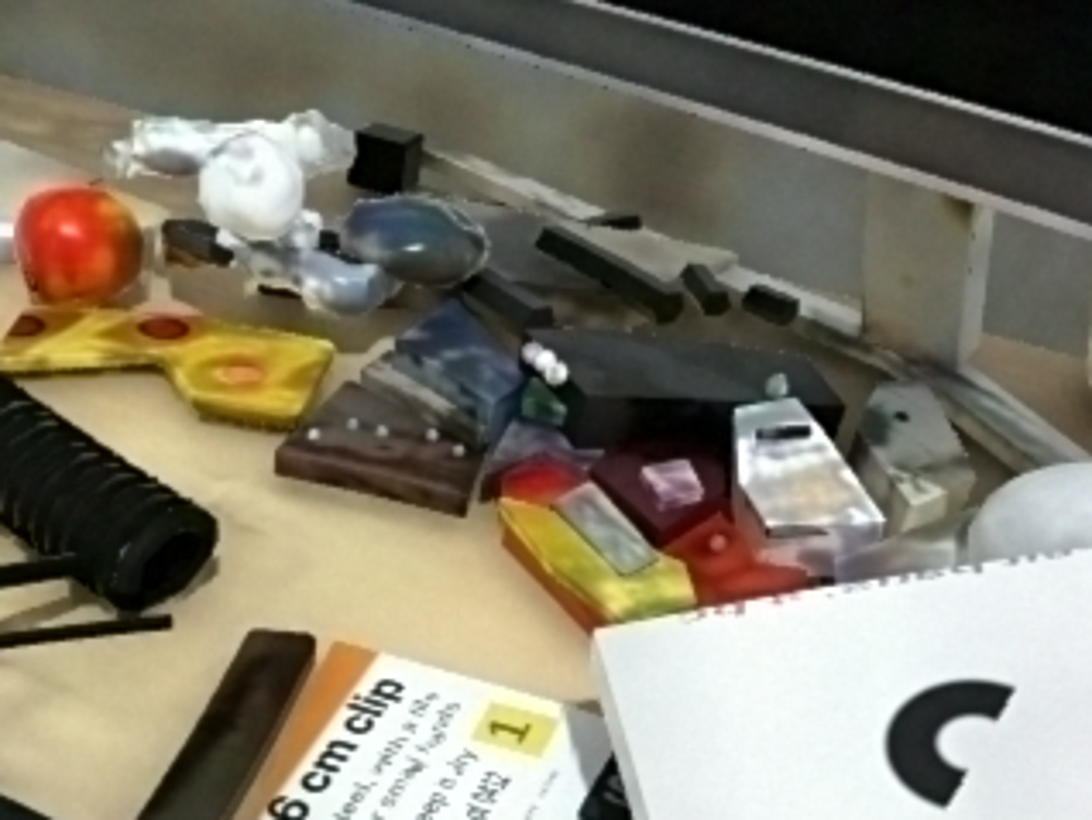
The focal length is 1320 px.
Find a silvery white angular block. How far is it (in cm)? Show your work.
Position in the image: (798, 471)
Edges: (735, 527), (837, 454)
Span in the image = sqrt((837 - 735)^2 + (527 - 454)^2) = 125 px
Actual span: about 2.7 cm
Distance from the camera = focal length * actual span / span in the image = 1320 * 2.7 / 125 = 28.5 cm
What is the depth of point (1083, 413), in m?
0.391
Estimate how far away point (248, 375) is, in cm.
33.8
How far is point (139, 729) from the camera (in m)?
0.237
